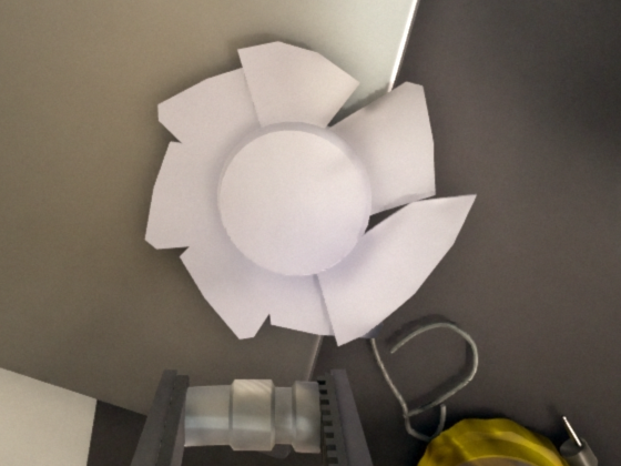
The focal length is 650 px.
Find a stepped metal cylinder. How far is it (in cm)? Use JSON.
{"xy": [271, 417], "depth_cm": 15.5}
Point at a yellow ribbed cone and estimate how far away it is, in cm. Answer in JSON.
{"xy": [464, 437], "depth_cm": 22.0}
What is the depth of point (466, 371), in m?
0.226
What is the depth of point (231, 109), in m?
0.197
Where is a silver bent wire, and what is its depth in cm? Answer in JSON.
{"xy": [395, 391], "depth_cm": 22.7}
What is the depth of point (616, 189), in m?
0.205
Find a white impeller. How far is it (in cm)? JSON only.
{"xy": [285, 169], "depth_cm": 19.0}
